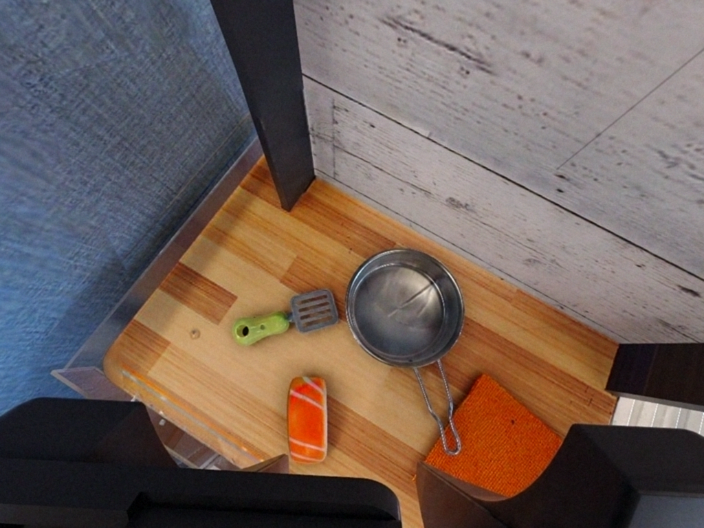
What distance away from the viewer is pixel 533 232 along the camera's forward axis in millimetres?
205

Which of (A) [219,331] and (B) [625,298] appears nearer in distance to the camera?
(B) [625,298]

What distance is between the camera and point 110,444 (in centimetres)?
4.2

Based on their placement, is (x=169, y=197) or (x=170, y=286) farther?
(x=169, y=197)

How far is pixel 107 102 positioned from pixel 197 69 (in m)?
0.086

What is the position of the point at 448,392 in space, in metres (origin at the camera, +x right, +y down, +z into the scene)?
(0.076, 0.100, 0.235)

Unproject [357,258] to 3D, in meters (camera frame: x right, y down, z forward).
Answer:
(0.006, -0.005, 0.287)

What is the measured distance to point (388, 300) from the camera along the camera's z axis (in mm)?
277

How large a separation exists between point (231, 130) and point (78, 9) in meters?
0.172

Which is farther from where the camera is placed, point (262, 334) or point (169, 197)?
point (169, 197)

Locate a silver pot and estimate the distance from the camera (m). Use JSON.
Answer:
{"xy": [403, 283], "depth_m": 0.281}

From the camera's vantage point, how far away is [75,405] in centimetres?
4.6

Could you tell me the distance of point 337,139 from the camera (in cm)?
23.4

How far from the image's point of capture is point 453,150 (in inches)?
7.12

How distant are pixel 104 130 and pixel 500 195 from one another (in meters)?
0.290

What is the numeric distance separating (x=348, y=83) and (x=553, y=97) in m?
0.109

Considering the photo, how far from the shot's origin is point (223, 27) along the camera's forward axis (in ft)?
0.409

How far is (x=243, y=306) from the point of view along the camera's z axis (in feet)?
0.890
